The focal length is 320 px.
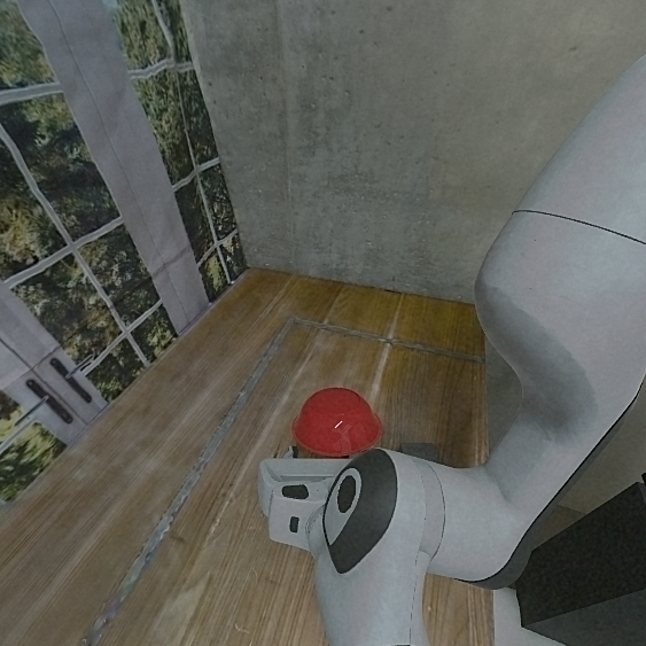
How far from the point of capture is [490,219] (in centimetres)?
78.2

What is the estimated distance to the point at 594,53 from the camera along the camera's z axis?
1.925 ft

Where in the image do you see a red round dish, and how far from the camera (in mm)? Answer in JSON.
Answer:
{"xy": [336, 434], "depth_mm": 503}

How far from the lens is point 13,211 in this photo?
17.41 inches

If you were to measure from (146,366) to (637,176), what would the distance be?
820 millimetres

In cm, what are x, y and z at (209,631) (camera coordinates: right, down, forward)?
(-14.5, 39.2, 37.7)

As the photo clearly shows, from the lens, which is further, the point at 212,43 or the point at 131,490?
the point at 212,43

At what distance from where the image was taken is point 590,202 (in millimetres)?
175

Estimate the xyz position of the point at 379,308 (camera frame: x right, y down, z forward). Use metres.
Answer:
(0.154, -0.040, 0.903)

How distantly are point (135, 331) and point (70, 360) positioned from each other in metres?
0.150

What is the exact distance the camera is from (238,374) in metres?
0.709

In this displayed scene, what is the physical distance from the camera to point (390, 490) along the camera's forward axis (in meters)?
0.257

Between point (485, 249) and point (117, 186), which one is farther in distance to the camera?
point (485, 249)

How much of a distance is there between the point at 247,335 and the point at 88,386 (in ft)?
1.155

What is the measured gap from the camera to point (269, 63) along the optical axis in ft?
2.432

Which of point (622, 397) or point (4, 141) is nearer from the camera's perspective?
point (622, 397)

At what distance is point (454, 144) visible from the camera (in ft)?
2.361

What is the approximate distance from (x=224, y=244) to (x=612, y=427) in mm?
960
